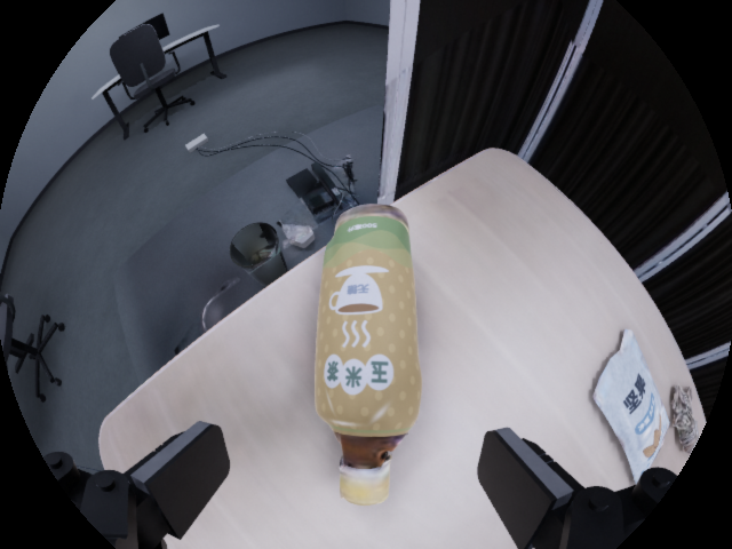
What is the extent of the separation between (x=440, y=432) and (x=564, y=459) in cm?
14.0

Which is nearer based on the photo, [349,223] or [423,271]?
[349,223]

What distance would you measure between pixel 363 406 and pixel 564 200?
373mm

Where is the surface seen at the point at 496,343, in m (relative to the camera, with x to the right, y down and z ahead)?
(0.114, 0.060, 0.198)

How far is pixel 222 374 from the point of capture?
0.183 meters

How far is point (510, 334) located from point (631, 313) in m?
0.221

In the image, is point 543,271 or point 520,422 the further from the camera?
point 543,271

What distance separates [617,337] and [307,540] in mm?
378

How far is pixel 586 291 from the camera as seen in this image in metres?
0.219

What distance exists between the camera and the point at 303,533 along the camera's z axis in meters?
0.124

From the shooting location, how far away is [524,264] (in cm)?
23.3

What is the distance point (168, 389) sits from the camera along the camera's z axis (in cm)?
17.2

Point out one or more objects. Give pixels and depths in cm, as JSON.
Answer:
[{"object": "yellow tea bottle", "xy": [355, 364], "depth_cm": 13.4}, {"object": "dark grey bucket", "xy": [259, 248], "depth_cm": 92.6}]

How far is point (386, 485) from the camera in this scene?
0.119 metres

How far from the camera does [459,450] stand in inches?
6.26

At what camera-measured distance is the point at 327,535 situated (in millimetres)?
125

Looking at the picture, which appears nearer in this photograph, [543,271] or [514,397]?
[514,397]

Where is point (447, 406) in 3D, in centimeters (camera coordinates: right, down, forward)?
(6.4, 10.4, 17.6)
